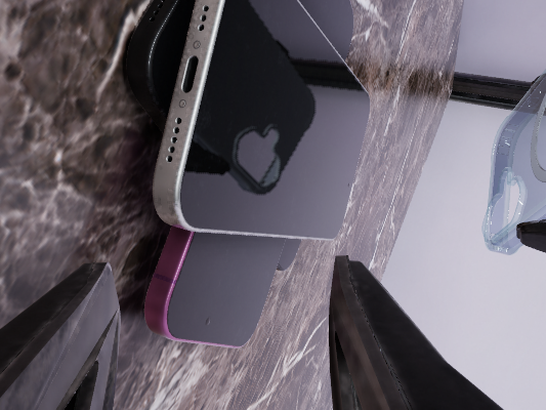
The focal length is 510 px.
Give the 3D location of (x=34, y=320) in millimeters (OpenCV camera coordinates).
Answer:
(-34, 16, 73)

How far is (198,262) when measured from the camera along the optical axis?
0.148 metres

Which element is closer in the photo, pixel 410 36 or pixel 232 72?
pixel 232 72

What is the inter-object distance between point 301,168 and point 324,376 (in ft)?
0.988

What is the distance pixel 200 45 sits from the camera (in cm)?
11.7

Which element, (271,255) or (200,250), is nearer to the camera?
(200,250)

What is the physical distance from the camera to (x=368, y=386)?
68mm

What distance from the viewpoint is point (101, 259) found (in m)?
0.138

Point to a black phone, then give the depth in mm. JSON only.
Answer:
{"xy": [254, 82], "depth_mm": 138}

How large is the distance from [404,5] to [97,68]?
0.304 m

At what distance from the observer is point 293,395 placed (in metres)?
0.360

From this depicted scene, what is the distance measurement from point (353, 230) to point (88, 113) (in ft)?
0.994

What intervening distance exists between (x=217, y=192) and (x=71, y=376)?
6.5cm

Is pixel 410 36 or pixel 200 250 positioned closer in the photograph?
pixel 200 250

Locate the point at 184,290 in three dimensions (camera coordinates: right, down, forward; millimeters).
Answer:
(-25, 24, 145)

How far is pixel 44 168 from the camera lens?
11.3 cm

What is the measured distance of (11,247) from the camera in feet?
0.361

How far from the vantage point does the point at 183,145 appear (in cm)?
11.6
